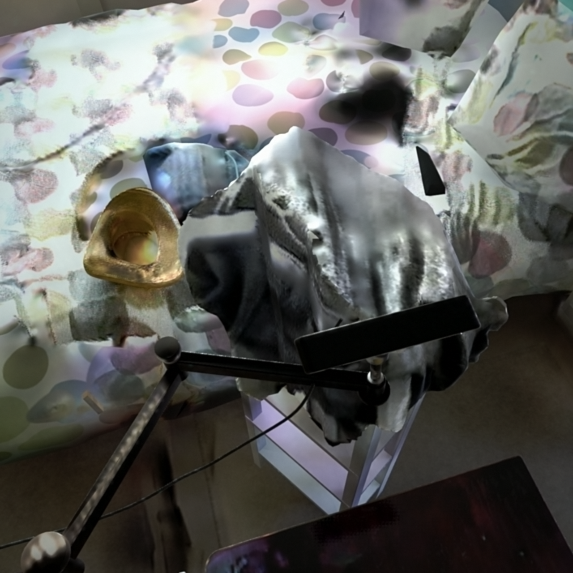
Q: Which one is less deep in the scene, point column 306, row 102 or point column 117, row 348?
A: point column 117, row 348
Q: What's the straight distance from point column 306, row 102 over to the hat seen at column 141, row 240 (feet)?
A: 2.5 ft
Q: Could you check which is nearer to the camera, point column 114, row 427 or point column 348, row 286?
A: point column 348, row 286
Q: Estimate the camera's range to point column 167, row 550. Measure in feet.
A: 4.9 ft
